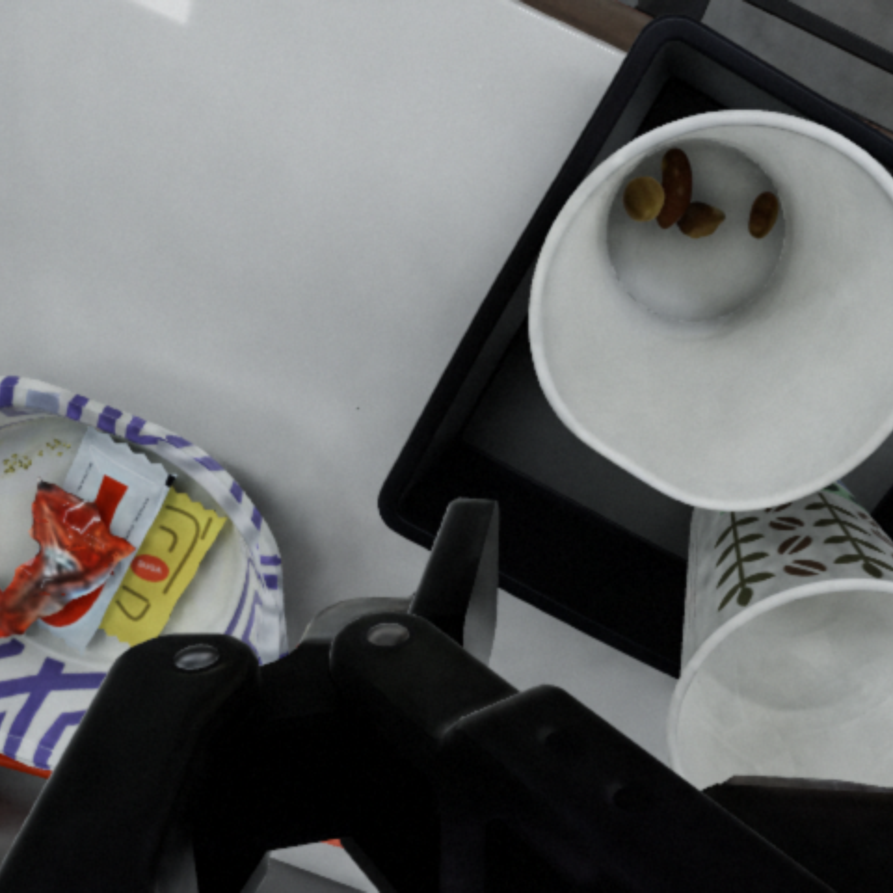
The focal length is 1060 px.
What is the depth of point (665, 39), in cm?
27.1
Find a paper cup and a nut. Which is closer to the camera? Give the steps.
Paper cup: at (786, 408), depth ~ 27.7 cm
Nut: at (763, 207), depth ~ 32.2 cm
Comparison: 27.7 < 32.2
Closer to the camera: paper cup
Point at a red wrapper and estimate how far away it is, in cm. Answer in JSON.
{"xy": [62, 534], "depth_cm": 36.6}
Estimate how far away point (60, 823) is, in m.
0.08
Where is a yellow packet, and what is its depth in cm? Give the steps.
Location: (151, 605)
Opposite edges: (133, 557), (185, 586)
Apparent size = sqrt((185 - 133)**2 + (586 - 557)**2) = 60 px
Physical size ~ 2.1 cm
Distance = focal length * physical size / apparent size = 1060 * 2.1 / 60 = 37.1 cm
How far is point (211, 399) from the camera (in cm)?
36.5
